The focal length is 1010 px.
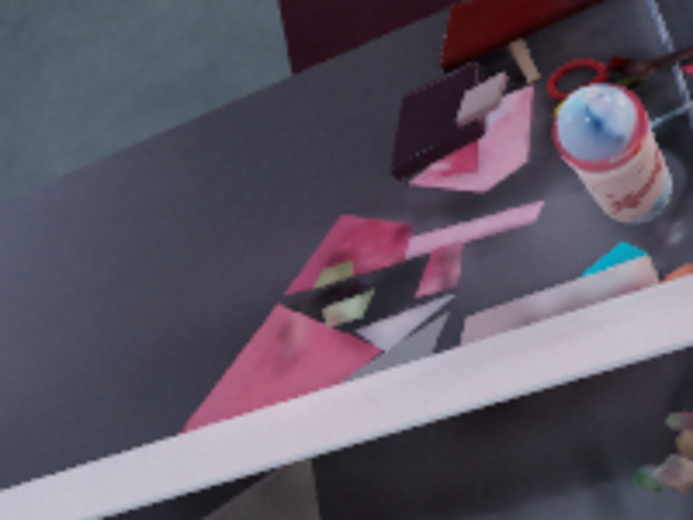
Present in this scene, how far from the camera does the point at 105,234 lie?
1.459 metres

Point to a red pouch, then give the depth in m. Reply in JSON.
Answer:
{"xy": [462, 43], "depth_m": 1.282}

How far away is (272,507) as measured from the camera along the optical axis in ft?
3.507

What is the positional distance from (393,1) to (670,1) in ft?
2.034

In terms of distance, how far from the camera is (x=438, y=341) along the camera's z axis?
1183 mm

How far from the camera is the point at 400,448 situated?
1158mm

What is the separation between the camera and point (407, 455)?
1.152 m

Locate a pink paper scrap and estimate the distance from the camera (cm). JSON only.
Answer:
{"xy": [362, 244], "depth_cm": 126.5}

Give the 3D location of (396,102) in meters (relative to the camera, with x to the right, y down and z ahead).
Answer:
(0.066, -0.209, 1.324)

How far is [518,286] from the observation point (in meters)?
1.165

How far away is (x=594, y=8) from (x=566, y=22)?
0.122ft

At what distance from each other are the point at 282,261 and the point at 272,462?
58.1 cm

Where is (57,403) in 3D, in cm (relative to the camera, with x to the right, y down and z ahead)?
(-39.4, 19.4, 138.7)

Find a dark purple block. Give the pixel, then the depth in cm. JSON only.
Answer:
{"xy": [455, 112], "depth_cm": 123.8}

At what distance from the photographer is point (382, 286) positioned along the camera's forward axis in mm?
1239

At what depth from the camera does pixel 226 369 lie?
129.2 cm
